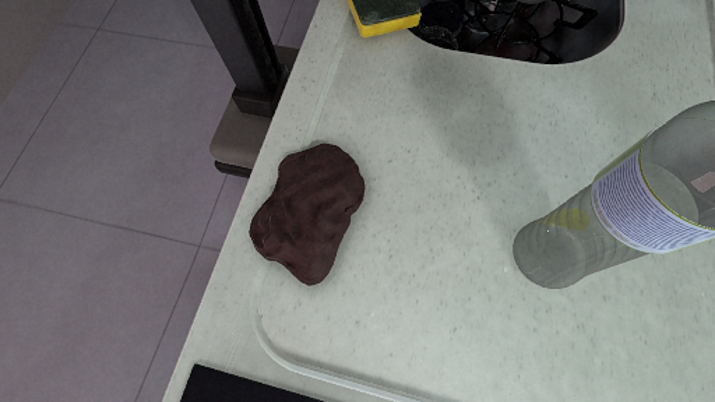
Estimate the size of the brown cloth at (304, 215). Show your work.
Actual size ~ 13.2 cm
Opposite edges: (281, 263), (339, 147)
Size in pixels = sqrt((339 - 281)**2 + (263 - 147)**2) = 130 px
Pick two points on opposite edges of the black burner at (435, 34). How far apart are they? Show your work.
Actual size ~ 5.7 cm
Opposite edges: (421, 30), (456, 40)
Size in pixels = sqrt((456 - 421)**2 + (40 - 30)**2) = 36 px
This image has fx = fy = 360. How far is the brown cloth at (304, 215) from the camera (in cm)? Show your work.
Depth = focal length * actual size / size in pixels = 360 * 13.2 / 130 = 36.6 cm
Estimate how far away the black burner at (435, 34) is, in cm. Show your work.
Depth = focal length * actual size / size in pixels = 360 * 5.7 / 36 = 57.0 cm
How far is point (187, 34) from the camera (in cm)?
156.9
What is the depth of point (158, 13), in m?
1.62
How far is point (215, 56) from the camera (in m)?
1.51
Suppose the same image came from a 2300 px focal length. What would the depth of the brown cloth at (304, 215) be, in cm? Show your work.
Depth = focal length * actual size / size in pixels = 2300 * 13.2 / 130 = 233.5 cm
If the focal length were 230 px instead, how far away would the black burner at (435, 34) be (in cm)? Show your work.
Depth = focal length * actual size / size in pixels = 230 * 5.7 / 36 = 36.4 cm
